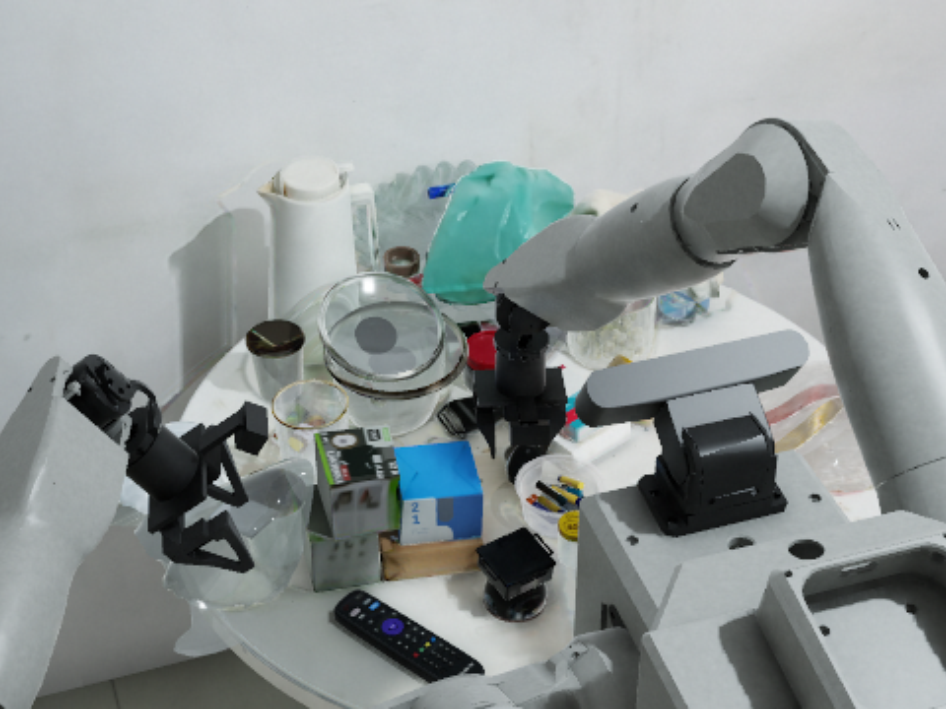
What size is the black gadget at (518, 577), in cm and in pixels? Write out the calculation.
True size ≈ 9.8 cm
Edges: (511, 532), (525, 622)
Size in the image = √((525 - 511)² + (622 - 532)²) = 91 px
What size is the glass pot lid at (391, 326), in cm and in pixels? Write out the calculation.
True size ≈ 15.7 cm
Edges: (317, 326), (445, 326)
Size in the image = 445 - 317 = 128 px
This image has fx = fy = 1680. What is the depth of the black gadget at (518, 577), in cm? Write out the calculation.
Distance from the camera = focal length · true size / size in the image = 1680 · 9.8 / 91 = 180.9 cm
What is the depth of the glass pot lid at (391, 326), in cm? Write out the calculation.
Distance from the camera = focal length · true size / size in the image = 1680 · 15.7 / 128 = 206.1 cm
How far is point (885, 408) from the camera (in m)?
1.33
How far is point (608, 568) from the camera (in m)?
1.25
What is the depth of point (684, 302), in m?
2.19
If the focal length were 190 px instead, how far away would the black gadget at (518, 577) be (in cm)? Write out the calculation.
Distance from the camera = focal length · true size / size in the image = 190 · 9.8 / 91 = 20.5 cm
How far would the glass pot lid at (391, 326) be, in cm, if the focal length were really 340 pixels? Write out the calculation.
Distance from the camera = focal length · true size / size in the image = 340 · 15.7 / 128 = 41.7 cm
